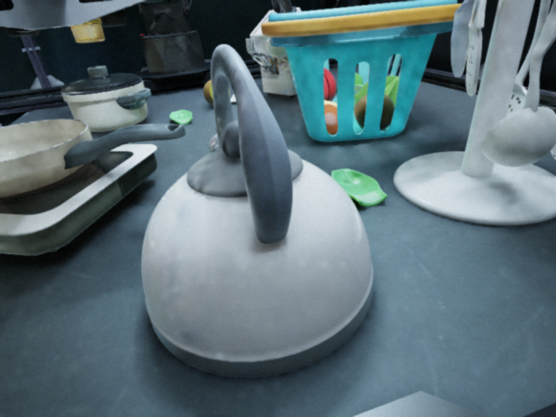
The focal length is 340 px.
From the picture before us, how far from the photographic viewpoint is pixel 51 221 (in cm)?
21.5

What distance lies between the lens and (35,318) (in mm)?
191

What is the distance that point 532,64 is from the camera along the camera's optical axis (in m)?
0.198

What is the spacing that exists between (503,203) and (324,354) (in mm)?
173

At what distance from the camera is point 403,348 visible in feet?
0.506

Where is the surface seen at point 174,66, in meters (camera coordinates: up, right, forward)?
(0.306, -0.223, 0.732)

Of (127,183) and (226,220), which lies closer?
(226,220)

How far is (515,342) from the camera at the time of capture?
5.99 inches

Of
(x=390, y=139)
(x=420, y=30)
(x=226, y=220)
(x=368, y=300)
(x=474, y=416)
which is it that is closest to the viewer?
(x=474, y=416)

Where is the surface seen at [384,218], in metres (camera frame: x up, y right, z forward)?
(-0.007, 0.077, 0.247)

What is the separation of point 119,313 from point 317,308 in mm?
115

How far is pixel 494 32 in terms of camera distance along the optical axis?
0.221m

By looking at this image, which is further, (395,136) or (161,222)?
(395,136)

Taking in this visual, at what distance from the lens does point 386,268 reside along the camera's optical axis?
0.659 feet

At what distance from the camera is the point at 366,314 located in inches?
6.80

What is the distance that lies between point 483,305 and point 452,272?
2.6cm

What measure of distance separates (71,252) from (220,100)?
0.159m
